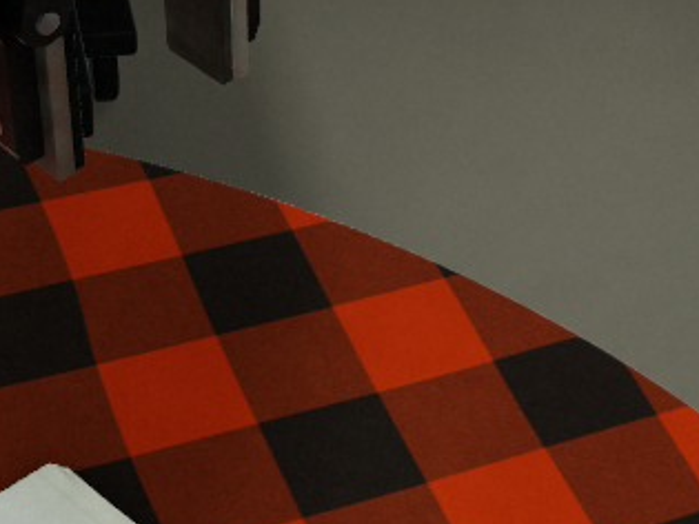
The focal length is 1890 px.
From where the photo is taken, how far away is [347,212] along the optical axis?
179.8cm

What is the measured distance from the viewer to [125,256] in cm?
64.3

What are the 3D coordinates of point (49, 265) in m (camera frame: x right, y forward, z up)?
(-0.099, 0.638, -0.001)

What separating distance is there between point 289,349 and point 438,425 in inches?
2.22

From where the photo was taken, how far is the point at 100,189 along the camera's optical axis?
0.667m

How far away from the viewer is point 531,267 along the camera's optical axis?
175.6cm

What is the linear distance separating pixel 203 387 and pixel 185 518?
5.2 cm

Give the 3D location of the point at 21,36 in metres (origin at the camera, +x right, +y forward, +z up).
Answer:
(-0.066, 0.382, 0.045)

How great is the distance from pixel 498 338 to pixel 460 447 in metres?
0.050

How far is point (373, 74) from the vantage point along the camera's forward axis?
1958 mm

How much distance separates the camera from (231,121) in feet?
6.194

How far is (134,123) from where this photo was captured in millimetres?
1876

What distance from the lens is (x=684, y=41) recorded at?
6.684 ft

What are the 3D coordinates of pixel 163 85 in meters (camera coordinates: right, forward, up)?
(-0.188, 1.923, 0.179)

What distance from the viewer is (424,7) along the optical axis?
6.732 feet
